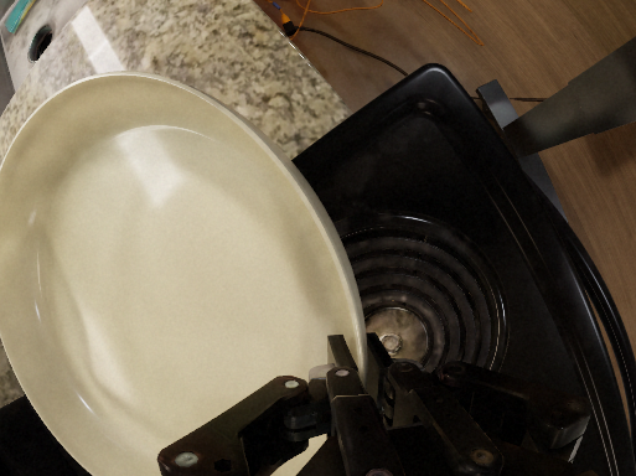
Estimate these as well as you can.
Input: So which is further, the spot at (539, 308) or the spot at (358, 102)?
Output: the spot at (358, 102)
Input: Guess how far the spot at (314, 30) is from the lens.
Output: 109.4 centimeters
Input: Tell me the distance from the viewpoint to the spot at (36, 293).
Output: 23.0 centimeters
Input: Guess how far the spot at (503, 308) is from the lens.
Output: 22.7 centimeters
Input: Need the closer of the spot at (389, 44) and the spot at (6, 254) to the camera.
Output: the spot at (6, 254)
